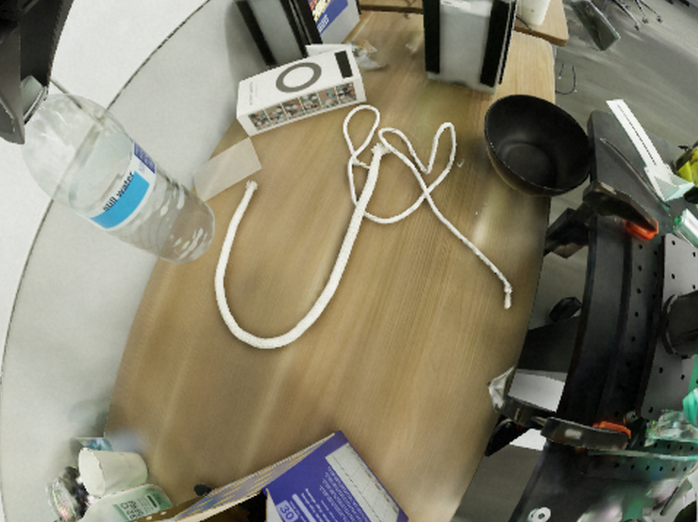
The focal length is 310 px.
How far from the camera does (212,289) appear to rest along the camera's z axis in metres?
0.459

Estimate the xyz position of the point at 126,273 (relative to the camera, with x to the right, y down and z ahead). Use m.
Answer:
(-0.415, 0.025, 0.477)

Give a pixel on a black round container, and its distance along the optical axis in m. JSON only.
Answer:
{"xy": [526, 134], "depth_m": 0.416}

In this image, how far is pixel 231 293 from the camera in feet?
1.476

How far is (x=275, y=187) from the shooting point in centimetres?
49.1

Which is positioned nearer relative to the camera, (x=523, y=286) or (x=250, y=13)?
(x=523, y=286)

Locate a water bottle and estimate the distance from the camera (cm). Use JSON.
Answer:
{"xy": [98, 190], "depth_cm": 12.8}

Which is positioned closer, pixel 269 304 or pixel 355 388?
pixel 355 388

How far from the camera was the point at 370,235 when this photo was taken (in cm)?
43.2

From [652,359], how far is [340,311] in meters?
0.375

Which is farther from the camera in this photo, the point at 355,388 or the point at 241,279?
the point at 241,279

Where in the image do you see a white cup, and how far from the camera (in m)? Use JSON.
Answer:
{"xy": [124, 465], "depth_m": 0.340}

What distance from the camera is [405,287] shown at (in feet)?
1.314

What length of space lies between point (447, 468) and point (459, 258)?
27.8 centimetres

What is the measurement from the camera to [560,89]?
111.0cm

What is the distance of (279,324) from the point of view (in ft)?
1.379

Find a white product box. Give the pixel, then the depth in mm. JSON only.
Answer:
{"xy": [330, 91], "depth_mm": 476}

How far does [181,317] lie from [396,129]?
0.472m

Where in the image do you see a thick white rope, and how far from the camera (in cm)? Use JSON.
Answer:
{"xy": [263, 343], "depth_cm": 40.2}

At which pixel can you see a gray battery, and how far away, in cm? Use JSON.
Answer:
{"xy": [453, 31], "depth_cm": 37.6}

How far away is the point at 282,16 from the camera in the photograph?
43.7 cm

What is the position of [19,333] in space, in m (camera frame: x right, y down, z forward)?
(-0.510, 0.115, 0.277)

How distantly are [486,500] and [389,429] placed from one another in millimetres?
789
